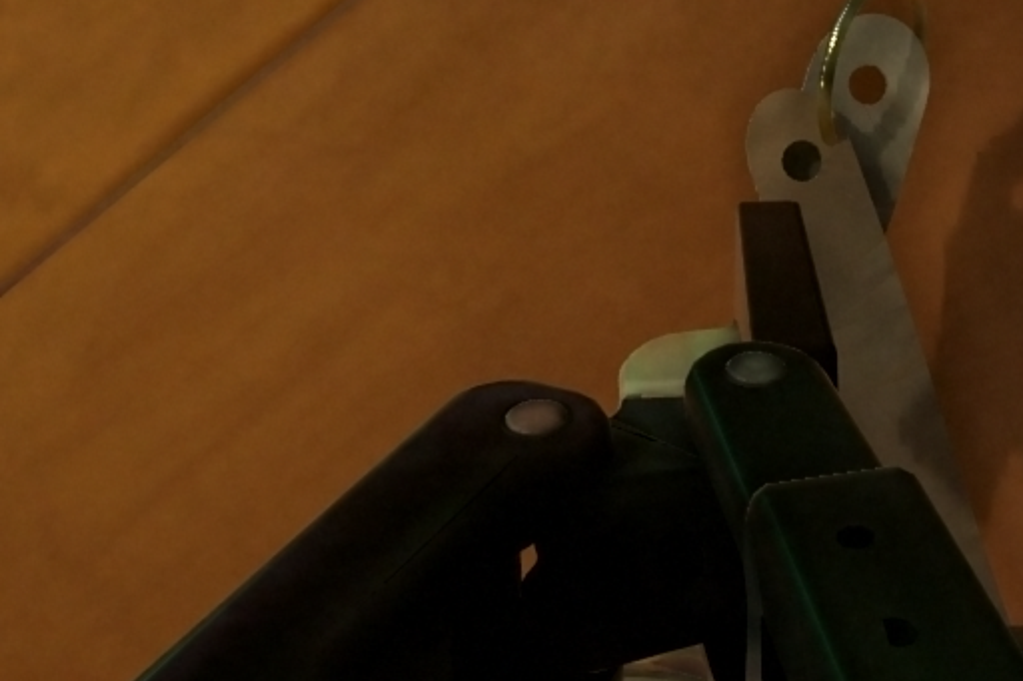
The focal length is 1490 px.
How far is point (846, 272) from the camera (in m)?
0.198
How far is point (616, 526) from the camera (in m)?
0.115
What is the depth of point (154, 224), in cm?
22.7
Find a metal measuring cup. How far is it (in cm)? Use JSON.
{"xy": [888, 162], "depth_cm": 20.5}
